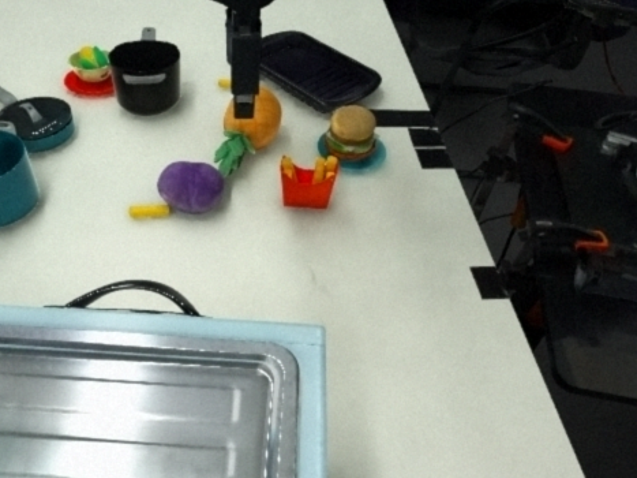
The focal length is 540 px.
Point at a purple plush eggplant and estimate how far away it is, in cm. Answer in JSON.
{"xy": [186, 190], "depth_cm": 69.3}
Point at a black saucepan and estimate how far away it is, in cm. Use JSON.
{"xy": [150, 88], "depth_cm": 83.9}
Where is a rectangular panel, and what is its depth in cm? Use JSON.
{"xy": [187, 456], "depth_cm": 31.1}
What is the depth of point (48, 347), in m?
0.355
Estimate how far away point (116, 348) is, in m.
0.353
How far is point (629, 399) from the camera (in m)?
0.562
